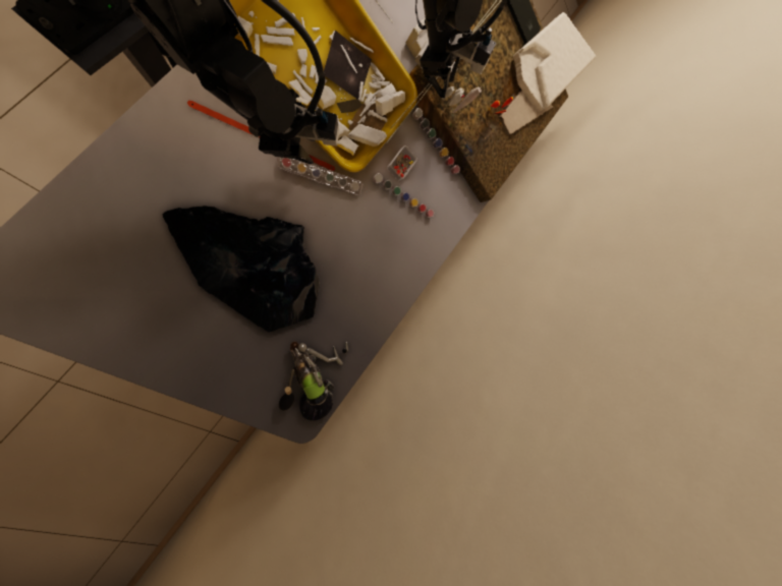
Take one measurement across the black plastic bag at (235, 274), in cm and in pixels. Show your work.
Actual size ≈ 21.2 cm
Opposite edges: (230, 307), (246, 216)
Size in the image = √((246 - 230)² + (307 - 216)²) = 92 px
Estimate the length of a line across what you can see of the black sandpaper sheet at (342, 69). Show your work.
Actual size ≈ 10.5 cm
Opposite edges: (334, 82), (358, 48)
Size in the image = √((358 - 334)² + (82 - 48)²) = 42 px
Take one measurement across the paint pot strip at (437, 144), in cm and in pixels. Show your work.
Actual size ≈ 20.6 cm
Opposite edges: (415, 110), (456, 172)
Size in the image = √((456 - 415)² + (172 - 110)²) = 74 px
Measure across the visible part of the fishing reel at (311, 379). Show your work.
Actual size ≈ 18.7 cm
Opposite edges: (304, 417), (317, 352)
Size in the image = √((317 - 304)² + (417 - 352)²) = 66 px
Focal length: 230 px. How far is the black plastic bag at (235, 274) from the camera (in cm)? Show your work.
Depth = focal length · actual size / size in the image = 230 · 21.2 / 92 = 53.0 cm
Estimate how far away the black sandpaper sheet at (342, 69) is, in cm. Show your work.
Depth = focal length · actual size / size in the image = 230 · 10.5 / 42 = 57.5 cm
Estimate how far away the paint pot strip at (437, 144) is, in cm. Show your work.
Depth = focal length · actual size / size in the image = 230 · 20.6 / 74 = 64.0 cm
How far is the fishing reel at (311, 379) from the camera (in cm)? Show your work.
Depth = focal length · actual size / size in the image = 230 · 18.7 / 66 = 65.2 cm
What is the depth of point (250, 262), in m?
0.536
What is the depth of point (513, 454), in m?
0.402
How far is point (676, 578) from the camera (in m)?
0.241
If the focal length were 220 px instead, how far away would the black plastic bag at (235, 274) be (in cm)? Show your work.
Depth = focal length · actual size / size in the image = 220 · 21.2 / 92 = 50.7 cm
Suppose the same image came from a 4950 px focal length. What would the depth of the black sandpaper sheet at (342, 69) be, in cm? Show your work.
Depth = focal length · actual size / size in the image = 4950 · 10.5 / 42 = 1237.5 cm
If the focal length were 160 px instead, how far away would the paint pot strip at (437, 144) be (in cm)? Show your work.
Depth = focal length · actual size / size in the image = 160 · 20.6 / 74 = 44.5 cm
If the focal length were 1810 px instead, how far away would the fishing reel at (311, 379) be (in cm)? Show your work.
Depth = focal length · actual size / size in the image = 1810 · 18.7 / 66 = 512.8 cm
